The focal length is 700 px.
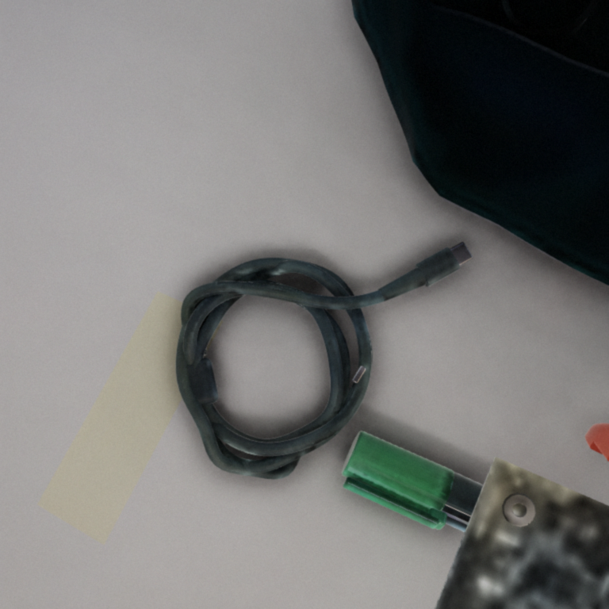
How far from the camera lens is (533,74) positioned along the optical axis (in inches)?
8.26

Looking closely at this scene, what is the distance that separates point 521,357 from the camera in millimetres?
252

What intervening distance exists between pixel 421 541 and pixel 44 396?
0.464ft

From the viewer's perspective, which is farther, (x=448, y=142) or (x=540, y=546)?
(x=448, y=142)

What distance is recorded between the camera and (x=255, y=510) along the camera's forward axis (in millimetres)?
242

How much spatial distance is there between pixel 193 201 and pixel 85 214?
0.132 ft

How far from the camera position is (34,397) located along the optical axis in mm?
249

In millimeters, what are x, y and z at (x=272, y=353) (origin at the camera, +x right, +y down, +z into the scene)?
(-12, 18, 252)

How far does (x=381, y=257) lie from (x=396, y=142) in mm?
45

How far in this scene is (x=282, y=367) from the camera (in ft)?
0.823

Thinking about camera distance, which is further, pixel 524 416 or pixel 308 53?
pixel 308 53

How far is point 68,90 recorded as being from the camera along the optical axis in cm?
26.9

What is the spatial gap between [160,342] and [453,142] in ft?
0.402

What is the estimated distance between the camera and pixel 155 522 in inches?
9.50

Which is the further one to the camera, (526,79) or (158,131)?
(158,131)

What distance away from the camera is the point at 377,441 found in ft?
0.767

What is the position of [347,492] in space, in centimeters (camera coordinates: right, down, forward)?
(1.5, 6.6, 24.4)
